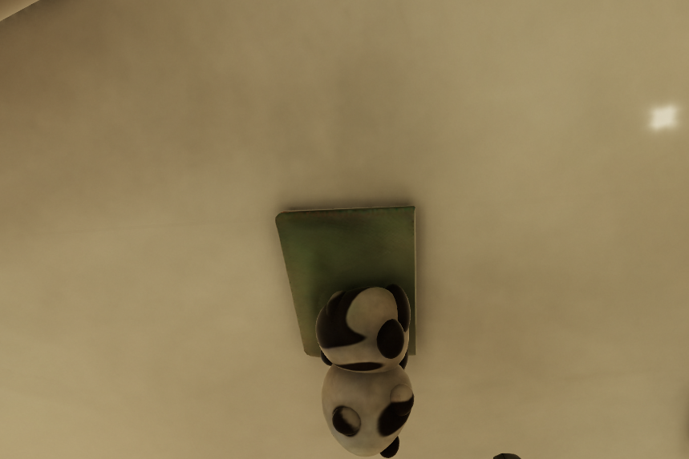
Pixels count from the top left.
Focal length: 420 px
- Would the black white panda figurine at x=378, y=336 go between two walls 2 inches apart?
A. No
B. Yes
- B
- what length is the black white panda figurine at x=378, y=336
A. 4.4 inches
B. 2.1 inches
C. 9.2 inches
- B
